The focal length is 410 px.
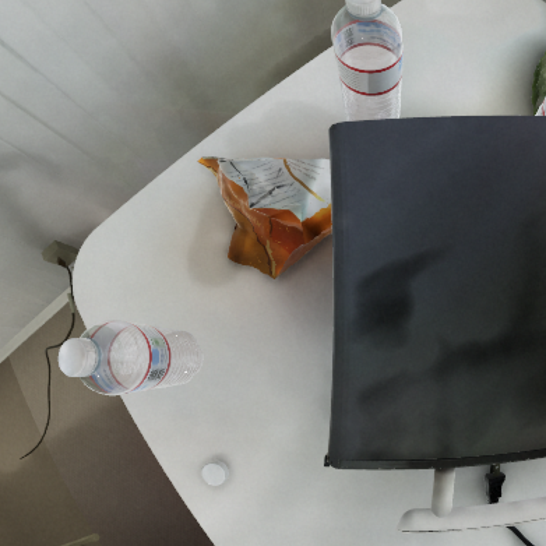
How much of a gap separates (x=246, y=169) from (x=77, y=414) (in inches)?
50.37

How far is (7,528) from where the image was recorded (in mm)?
1257

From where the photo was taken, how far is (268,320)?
1.413 feet

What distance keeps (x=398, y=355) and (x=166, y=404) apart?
31.7 cm

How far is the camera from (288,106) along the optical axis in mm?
469

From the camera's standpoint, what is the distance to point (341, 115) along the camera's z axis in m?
0.452

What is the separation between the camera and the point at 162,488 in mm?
1165

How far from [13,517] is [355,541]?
64.97 inches

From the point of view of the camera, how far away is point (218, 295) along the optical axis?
44.7 centimetres

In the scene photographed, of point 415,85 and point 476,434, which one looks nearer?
point 476,434

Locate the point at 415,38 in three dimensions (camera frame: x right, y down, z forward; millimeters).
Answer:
(193, -299, 447)

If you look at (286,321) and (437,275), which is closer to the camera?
(437,275)

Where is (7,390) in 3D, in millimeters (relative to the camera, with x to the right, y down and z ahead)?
(-1055, 505, 1359)

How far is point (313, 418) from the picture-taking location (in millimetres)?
403

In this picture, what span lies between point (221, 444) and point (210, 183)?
0.990 ft

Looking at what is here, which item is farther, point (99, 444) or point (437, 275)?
point (99, 444)

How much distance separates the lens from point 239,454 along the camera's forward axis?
0.411 metres

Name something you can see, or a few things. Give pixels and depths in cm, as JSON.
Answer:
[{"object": "black toaster oven", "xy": [478, 319], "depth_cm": 19.7}, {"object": "orange snack bag", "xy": [274, 228], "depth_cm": 39.0}]
